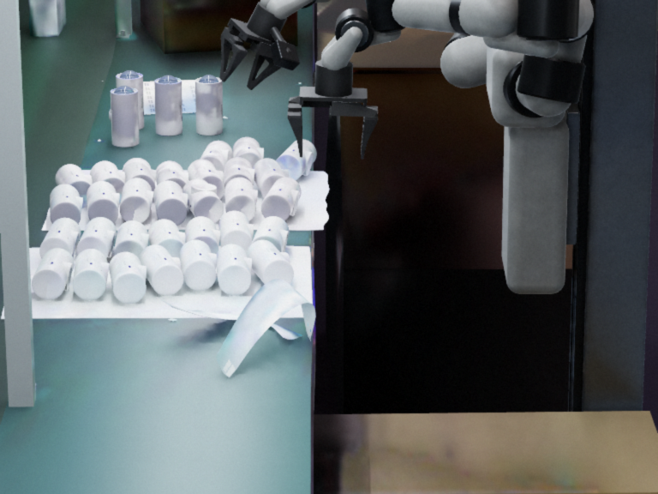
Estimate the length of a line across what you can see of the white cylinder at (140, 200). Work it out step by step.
Actual size: about 4.8 cm
Edge pixels: (121, 197), (151, 202)
Size in the image = sqrt((151 - 121)^2 + (202 - 197)^2) = 30 px
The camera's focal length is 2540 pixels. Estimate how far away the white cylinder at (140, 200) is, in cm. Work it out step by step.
Distance = focal length * actual size / size in the image = 2540 * 4.8 / 30 = 406.4 cm
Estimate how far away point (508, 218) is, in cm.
404.6
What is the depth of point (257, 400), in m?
3.319
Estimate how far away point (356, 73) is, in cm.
483.4
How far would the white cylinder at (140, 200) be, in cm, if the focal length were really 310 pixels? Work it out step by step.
Distance = focal length * actual size / size in the image = 310 * 4.8 / 30 = 49.6 cm
